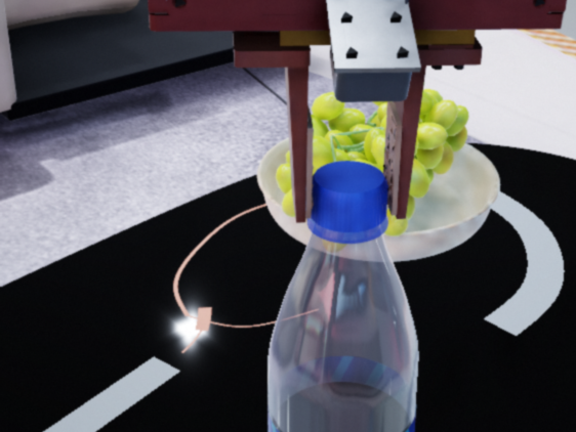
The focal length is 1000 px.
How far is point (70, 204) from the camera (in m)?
1.567
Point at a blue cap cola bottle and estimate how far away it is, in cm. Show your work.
Pixel: (348, 336)
Edge pixels: (267, 364), (417, 364)
Size in pixels = 417 - 267 = 150 px
Actual size ≈ 6.1 cm
Distance from the camera = focal length · actual size / size in pixels = 1000 · 6.1 / 150 = 40.7 cm
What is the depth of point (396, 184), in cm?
37.8
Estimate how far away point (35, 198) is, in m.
1.579
